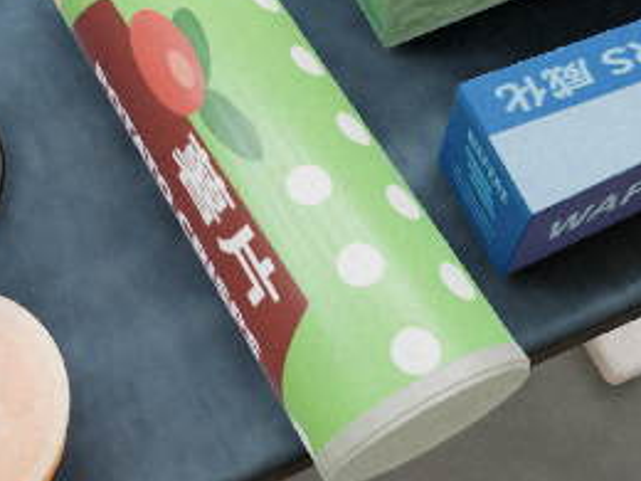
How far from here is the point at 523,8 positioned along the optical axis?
42.0cm

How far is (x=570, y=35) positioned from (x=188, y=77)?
0.163 m

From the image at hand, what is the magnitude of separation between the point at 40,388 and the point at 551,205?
0.162 meters

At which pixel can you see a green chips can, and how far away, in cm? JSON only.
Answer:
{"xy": [272, 183], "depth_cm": 31.0}

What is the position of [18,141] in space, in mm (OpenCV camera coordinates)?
(-115, -38, 391)

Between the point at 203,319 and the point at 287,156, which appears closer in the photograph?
the point at 287,156

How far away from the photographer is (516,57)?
41.1cm

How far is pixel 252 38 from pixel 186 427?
12.9 centimetres

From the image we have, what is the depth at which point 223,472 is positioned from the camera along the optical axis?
1.128 feet

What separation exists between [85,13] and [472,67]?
0.485ft

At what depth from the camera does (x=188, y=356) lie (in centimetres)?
35.9

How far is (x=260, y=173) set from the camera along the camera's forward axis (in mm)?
312

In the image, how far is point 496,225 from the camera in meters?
0.358

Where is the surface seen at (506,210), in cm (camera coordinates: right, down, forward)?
(5.8, -0.9, 34.6)

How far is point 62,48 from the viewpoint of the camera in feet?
1.342

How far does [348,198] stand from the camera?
309mm
